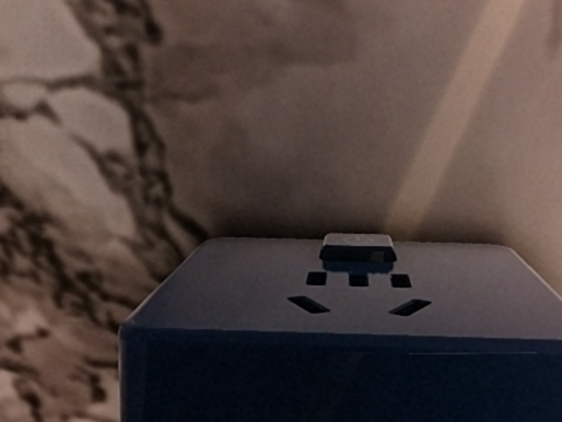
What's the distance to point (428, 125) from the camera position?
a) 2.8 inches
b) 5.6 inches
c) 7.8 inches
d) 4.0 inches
b)
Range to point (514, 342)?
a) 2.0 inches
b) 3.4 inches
b)
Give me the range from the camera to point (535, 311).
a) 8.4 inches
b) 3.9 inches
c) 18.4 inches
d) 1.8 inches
b)
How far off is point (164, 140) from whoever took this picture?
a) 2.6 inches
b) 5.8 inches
b)
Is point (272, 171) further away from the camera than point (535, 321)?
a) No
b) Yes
b)
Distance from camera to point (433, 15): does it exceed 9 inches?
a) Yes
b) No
b)
